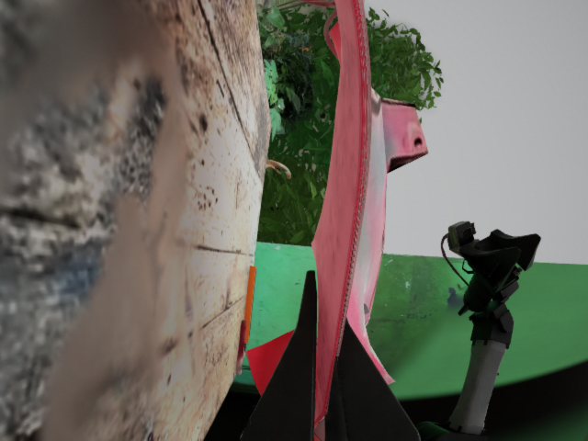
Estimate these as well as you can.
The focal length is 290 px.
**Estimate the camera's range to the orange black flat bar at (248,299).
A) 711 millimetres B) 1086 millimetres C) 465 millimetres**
C

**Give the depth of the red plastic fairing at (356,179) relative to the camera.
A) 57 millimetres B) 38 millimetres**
A

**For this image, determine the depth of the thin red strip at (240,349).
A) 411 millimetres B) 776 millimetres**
A

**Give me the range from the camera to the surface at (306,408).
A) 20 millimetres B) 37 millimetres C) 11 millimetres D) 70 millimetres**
D

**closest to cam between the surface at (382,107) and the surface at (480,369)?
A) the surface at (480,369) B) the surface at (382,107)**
B

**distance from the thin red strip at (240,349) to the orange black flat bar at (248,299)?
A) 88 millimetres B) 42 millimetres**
A

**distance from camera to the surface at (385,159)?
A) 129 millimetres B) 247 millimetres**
B

